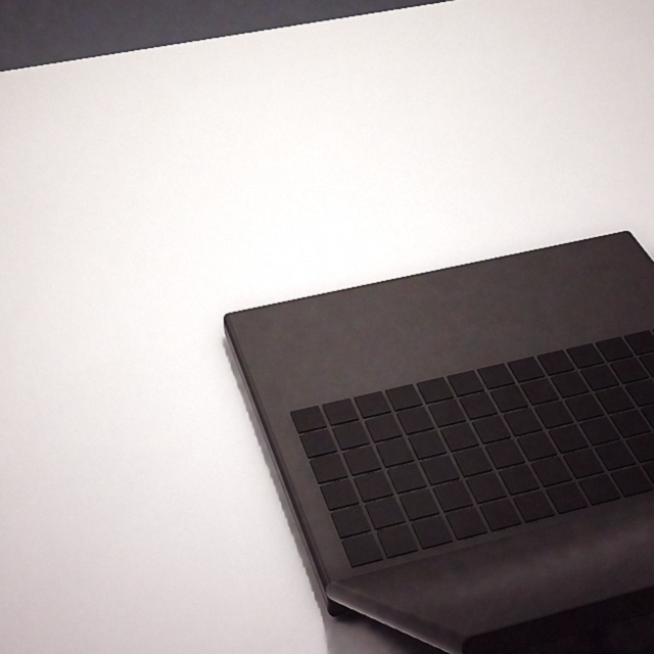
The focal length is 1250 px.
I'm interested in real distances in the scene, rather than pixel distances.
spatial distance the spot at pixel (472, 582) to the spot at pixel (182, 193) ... 359 millimetres
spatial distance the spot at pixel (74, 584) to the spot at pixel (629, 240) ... 330 millimetres
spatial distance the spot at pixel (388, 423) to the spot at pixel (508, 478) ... 59 millimetres
